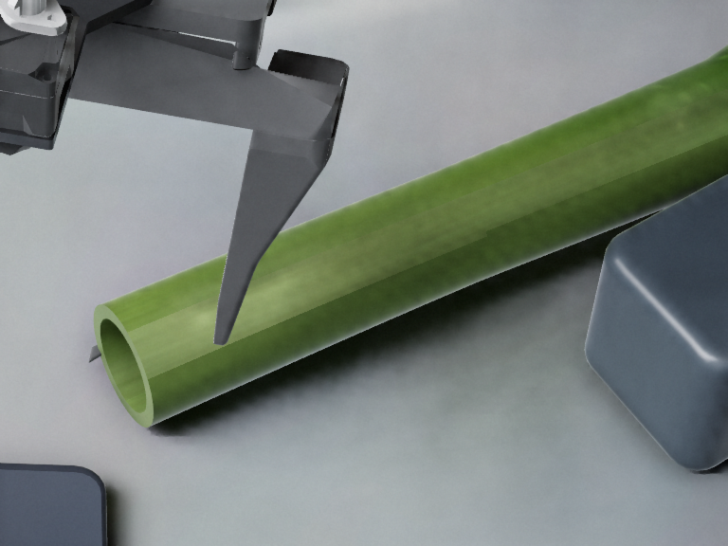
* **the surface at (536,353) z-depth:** 0.82 m
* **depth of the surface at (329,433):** 0.78 m
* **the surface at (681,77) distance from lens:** 0.84 m
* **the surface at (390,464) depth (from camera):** 0.78 m
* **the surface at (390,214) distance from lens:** 0.79 m
